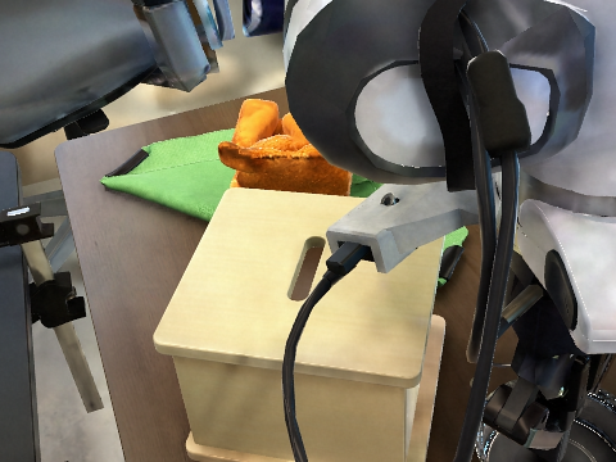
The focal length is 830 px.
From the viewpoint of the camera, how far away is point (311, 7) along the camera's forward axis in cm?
30.3

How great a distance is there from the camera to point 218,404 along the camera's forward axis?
1.634 feet

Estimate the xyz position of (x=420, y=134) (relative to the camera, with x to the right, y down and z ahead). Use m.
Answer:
(0.041, -0.035, 0.303)

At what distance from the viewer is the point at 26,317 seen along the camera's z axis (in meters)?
0.634

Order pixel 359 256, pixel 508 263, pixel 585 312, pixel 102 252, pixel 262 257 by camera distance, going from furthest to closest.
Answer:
pixel 102 252, pixel 262 257, pixel 359 256, pixel 585 312, pixel 508 263

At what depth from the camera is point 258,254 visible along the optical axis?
516 millimetres

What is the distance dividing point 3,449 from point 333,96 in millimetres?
372

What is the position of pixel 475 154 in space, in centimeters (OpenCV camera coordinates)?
(5.4, -2.5, 27.3)

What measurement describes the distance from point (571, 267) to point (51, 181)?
1.857 meters

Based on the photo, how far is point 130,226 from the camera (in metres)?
0.724

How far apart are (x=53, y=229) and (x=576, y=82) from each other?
492 mm

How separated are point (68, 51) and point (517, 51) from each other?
1.227 m

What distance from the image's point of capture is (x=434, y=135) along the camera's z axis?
0.994ft

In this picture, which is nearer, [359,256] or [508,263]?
[508,263]

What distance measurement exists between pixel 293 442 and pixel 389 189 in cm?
13.9

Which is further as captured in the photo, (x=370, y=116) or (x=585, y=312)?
(x=585, y=312)

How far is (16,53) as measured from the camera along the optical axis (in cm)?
139.8

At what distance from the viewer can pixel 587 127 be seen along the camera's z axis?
0.320m

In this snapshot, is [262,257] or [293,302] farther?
[262,257]

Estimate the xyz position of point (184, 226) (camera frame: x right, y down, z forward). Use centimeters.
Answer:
(-10.8, -0.4, 71.9)

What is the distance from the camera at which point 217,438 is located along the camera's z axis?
521 millimetres

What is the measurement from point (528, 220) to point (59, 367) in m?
1.353

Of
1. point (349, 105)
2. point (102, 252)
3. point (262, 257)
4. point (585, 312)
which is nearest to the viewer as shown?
point (349, 105)
